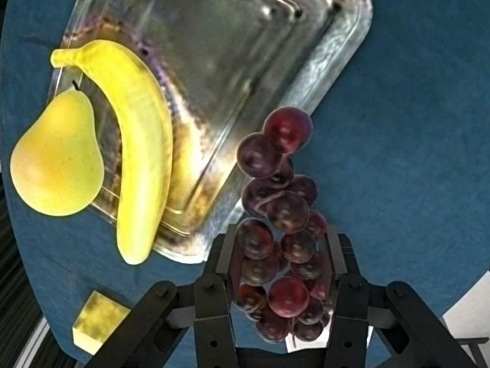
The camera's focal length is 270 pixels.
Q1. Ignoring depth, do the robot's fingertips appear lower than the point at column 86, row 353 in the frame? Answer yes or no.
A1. No.

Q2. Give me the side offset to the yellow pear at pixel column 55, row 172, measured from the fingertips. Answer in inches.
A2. 5.5 inches to the left.

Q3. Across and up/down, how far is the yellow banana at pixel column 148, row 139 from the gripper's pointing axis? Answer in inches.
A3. 3.3 inches to the left; 1.7 inches up.

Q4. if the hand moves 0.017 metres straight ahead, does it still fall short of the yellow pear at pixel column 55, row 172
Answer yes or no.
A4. No.

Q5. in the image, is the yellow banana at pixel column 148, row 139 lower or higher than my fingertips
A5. Higher.

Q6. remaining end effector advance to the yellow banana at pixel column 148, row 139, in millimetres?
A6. 42 millimetres.

